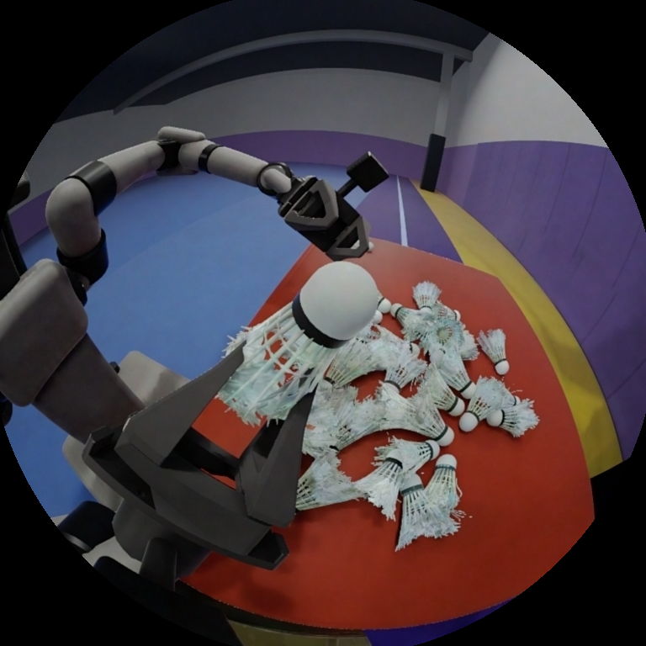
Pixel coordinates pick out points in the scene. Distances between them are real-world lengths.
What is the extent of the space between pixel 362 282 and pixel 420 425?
244 mm

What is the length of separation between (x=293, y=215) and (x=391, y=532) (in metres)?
0.37

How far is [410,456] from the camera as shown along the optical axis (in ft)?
0.65

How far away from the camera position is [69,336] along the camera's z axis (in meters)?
0.18

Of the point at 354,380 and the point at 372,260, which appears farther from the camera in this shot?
the point at 372,260

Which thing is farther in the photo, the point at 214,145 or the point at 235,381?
the point at 214,145

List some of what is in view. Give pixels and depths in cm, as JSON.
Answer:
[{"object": "white shuttlecock", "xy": [352, 293], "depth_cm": 6.8}]

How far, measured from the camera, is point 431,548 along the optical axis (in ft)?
0.49

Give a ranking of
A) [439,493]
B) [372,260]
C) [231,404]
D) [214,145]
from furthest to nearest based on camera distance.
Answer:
[372,260] > [214,145] > [439,493] > [231,404]

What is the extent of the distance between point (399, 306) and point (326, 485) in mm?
334

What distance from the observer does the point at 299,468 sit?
8.4 cm

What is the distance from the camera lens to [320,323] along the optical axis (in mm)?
73

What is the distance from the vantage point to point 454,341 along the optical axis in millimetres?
345

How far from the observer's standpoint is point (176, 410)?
6.9 centimetres

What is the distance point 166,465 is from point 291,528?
196 millimetres

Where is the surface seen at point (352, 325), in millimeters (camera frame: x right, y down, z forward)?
(9, 1, 72)

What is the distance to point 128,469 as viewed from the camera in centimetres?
6.0

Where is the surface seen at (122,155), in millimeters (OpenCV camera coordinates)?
(-327, -273, 200)
